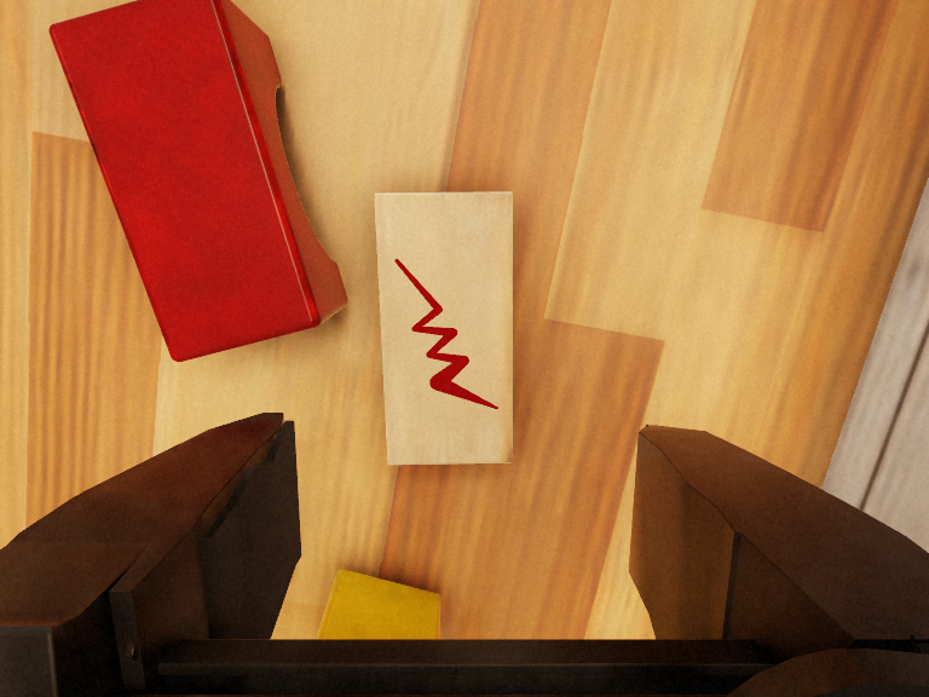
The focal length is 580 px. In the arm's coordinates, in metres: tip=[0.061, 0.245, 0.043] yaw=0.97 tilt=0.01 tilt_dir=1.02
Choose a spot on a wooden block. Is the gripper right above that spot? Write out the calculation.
Wooden block: at (461, 396)
Where the gripper would land: (463, 413)
Offset right in the picture ≈ -0.001 m
Offset up in the picture ≈ 0.004 m
Picture right, in the arm's axes = (cos(yaw), sin(yaw)) = (cos(0.97), sin(0.97)) = (0.565, 0.825)
Picture up, in the arm's axes = (-sin(yaw), cos(yaw)) = (-0.825, 0.565)
Move = offset right · picture right + offset up · picture up = -0.001 · (0.565, 0.825) + 0.004 · (-0.825, 0.565) = (-0.004, 0.001) m
New position = tip + move = (0.061, 0.245) + (-0.004, 0.001) = (0.057, 0.246) m
Distance to move = √((-0.004)² + 0.001²) = 0.004 m
Lined up (within 0.02 m)? 0.004 < 0.02, so yes
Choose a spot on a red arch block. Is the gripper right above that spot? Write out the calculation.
Red arch block: at (230, 243)
Where the gripper would land: (463, 413)
Offset right in the picture ≈ -0.043 m
Offset up in the picture ≈ 0.037 m
Picture right, in the arm's axes = (cos(yaw), sin(yaw)) = (cos(0.97), sin(0.97)) = (0.565, 0.825)
Picture up, in the arm's axes = (-sin(yaw), cos(yaw)) = (-0.825, 0.565)
Move = offset right · picture right + offset up · picture up = -0.043 · (0.565, 0.825) + 0.037 · (-0.825, 0.565) = (-0.055, -0.015) m
New position = tip + move = (0.061, 0.245) + (-0.055, -0.015) = (0.006, 0.230) m
Distance to move = √((-0.055)² + (-0.015)²) = 0.057 m
Lined up (within 0.02 m)? 0.057 ≥ 0.02, so no
